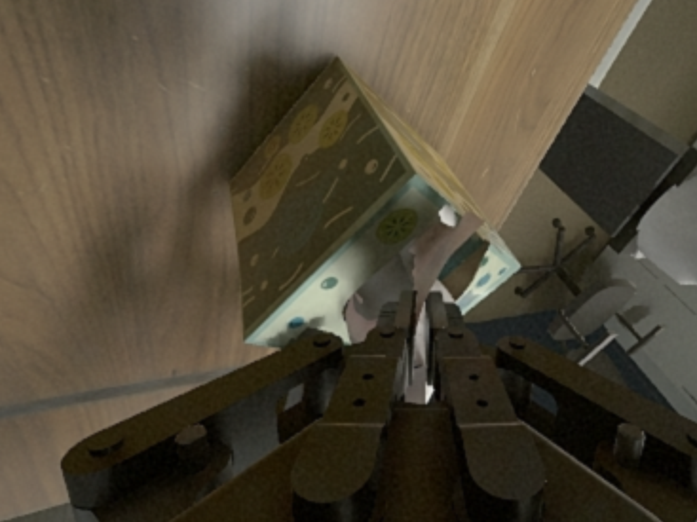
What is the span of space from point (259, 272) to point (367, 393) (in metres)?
0.132

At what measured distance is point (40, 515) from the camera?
152.2cm

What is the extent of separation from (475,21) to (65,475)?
0.274m

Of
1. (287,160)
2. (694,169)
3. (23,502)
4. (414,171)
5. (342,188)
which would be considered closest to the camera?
(414,171)

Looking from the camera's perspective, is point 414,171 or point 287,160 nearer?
point 414,171

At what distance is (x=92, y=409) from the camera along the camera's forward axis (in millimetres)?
417

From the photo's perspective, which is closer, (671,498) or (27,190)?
(671,498)

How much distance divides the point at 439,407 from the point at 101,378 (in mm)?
381

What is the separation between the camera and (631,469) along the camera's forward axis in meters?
0.063

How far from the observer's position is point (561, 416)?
82mm

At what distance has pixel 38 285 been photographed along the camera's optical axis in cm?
30.4

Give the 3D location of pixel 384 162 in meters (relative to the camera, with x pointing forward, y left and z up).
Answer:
(0.156, -0.019, 0.042)

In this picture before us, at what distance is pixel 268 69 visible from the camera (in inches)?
8.97

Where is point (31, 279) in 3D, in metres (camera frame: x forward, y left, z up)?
(0.300, 0.186, -0.011)

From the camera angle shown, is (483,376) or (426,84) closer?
(483,376)

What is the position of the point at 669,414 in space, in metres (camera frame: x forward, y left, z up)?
(0.066, -0.071, -0.034)

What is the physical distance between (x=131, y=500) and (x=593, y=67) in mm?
365

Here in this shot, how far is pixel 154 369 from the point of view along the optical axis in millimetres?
399

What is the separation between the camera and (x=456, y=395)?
7.4cm

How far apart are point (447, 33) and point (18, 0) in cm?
20.2

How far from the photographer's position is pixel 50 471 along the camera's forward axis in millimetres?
474

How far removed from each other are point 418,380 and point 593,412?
3.87 inches

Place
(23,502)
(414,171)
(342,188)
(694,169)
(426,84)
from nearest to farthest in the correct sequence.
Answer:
(414,171) → (342,188) → (426,84) → (694,169) → (23,502)
